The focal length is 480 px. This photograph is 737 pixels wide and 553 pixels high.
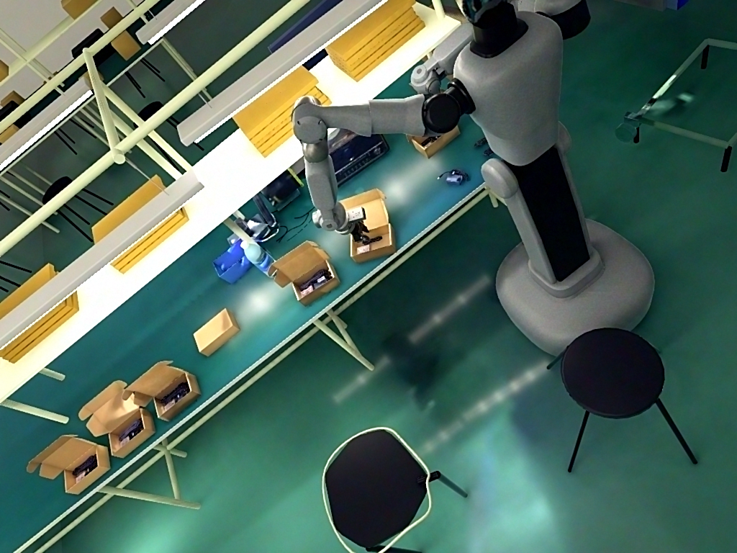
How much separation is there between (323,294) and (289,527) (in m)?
1.174

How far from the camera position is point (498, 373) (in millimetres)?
2185

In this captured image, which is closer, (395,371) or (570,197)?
(570,197)

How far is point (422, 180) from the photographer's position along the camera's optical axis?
6.382 ft

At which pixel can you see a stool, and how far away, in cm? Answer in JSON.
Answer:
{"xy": [612, 356], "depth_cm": 157.1}

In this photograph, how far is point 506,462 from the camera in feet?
6.522

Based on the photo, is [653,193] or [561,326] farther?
[653,193]

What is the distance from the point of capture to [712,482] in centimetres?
167.8

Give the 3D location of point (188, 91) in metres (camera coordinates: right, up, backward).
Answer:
(-0.468, 0.481, -1.258)

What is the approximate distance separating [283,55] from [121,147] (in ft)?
1.609

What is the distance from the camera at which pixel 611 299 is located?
6.167ft

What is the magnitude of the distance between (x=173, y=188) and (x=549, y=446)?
1689 millimetres

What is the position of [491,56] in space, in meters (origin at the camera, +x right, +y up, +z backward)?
(0.305, 0.546, -1.205)

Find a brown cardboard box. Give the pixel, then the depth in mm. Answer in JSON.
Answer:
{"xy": [80, 450], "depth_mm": 1894}

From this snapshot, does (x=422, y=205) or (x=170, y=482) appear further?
(x=170, y=482)

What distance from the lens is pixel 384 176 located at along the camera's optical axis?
6.719 feet

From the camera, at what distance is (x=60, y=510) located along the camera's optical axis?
74.50 inches

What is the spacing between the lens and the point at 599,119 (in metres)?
2.640

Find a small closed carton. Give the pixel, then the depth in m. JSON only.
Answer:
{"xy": [229, 325], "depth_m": 1.927}

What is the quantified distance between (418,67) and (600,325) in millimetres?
1176
